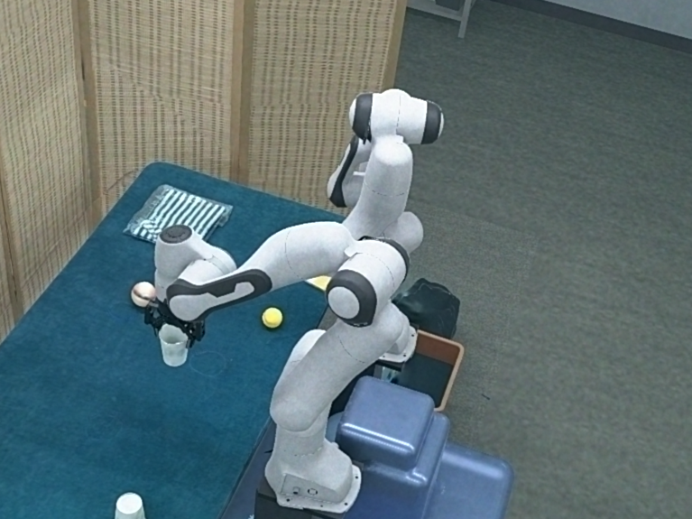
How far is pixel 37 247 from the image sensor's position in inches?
132.98

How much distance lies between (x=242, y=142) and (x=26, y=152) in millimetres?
695

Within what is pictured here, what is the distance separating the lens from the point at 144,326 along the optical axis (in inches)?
112.25

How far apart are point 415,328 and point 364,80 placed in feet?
3.06

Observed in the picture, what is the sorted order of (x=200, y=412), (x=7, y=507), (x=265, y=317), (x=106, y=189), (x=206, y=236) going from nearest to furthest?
(x=7, y=507) < (x=200, y=412) < (x=265, y=317) < (x=206, y=236) < (x=106, y=189)

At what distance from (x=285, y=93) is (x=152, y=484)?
1.41 m

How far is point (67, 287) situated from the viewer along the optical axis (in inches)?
115.19

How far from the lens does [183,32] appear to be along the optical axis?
3238 millimetres

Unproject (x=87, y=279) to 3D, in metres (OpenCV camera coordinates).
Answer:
(-0.701, 0.054, 2.957)

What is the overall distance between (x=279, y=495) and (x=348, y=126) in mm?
1468

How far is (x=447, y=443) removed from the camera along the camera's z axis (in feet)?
10.21

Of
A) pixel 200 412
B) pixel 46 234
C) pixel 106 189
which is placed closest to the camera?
pixel 200 412

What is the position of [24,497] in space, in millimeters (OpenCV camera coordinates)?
(-713, 529, 2433)

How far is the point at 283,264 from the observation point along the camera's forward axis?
2133 millimetres

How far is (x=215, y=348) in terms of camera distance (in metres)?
2.82

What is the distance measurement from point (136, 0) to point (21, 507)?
4.964ft

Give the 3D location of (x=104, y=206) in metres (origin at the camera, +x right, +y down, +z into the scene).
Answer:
(-0.825, -0.182, 3.707)

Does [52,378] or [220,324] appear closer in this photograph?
[52,378]

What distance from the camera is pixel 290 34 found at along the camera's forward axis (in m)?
3.27

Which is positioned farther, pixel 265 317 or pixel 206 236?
pixel 206 236

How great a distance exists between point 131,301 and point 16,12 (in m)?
0.82

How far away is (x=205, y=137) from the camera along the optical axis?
3.50 metres

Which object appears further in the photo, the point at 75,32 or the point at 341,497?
the point at 75,32
